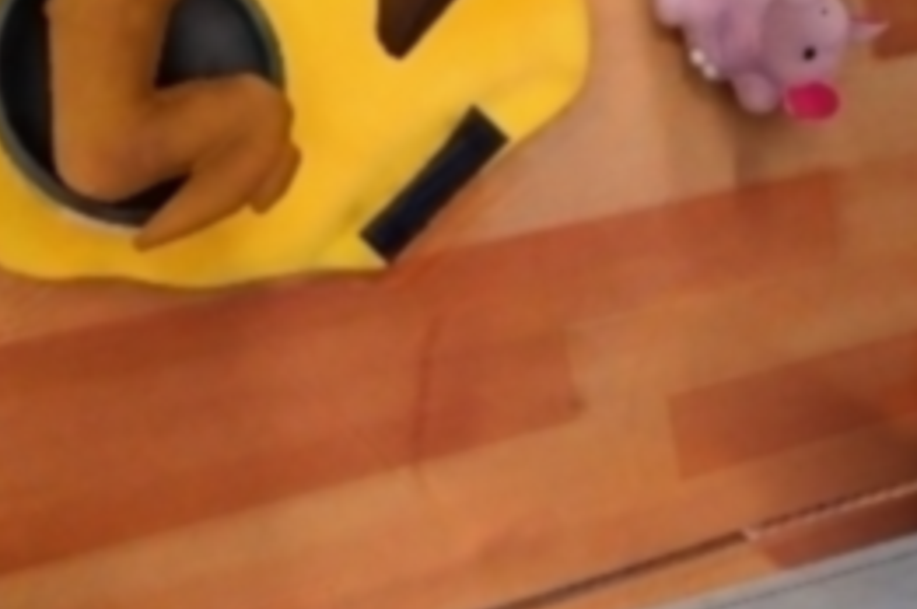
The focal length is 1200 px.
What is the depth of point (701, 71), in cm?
38.2
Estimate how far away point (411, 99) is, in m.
0.353
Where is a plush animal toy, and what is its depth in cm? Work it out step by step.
Location: (733, 36)
Opposite edges: (654, 3), (846, 42)
Apparent span = √((846 - 654)² + (42 - 3)²) = 196 px
Actual span ≈ 5.9 cm
Distance from the camera = focal length × actual span / apparent span = 1200 × 5.9 / 196 = 36.1 cm
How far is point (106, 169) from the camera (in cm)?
26.1
